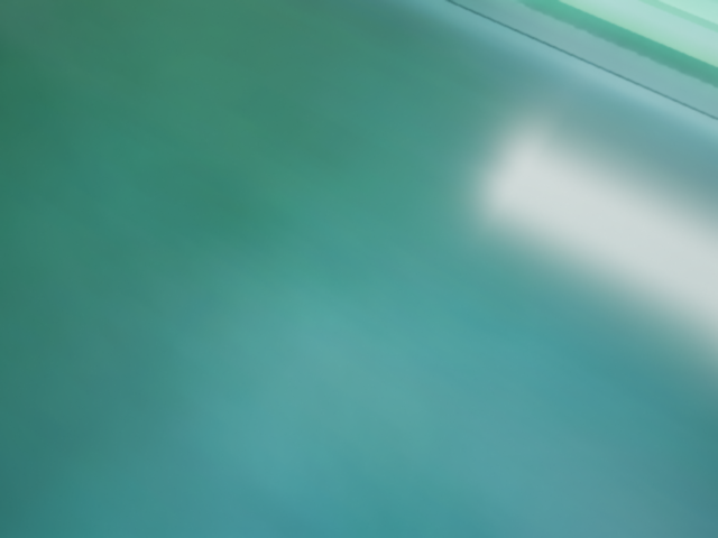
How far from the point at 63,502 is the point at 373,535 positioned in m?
0.068

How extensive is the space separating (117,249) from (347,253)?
0.199 feet

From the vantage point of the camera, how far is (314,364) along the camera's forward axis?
198 millimetres

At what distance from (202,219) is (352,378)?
0.063 metres

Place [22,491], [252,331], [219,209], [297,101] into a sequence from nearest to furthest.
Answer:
[22,491] < [252,331] < [219,209] < [297,101]

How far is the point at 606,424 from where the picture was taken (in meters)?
0.189

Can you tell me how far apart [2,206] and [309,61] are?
100mm

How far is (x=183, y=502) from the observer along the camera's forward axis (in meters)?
0.179

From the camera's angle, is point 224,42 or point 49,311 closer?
point 49,311

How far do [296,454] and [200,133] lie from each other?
0.102 m

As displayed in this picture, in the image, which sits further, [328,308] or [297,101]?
[297,101]

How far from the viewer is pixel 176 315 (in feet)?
0.673

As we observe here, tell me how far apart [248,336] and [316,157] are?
0.197ft

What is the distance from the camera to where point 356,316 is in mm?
205

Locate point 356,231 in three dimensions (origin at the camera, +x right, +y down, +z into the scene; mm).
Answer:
(-1, -10, 219)

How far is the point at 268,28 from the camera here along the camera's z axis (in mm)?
263

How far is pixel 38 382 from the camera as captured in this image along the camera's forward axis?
19.5 cm

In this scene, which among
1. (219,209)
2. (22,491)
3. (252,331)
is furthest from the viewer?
(219,209)

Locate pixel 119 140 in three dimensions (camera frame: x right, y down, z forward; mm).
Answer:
(-69, -37, 237)

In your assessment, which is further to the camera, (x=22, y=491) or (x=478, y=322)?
(x=478, y=322)

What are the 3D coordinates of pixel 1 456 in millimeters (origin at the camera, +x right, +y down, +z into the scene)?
(-81, 42, 185)

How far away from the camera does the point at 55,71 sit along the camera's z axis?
0.829 ft

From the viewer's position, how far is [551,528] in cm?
17.6
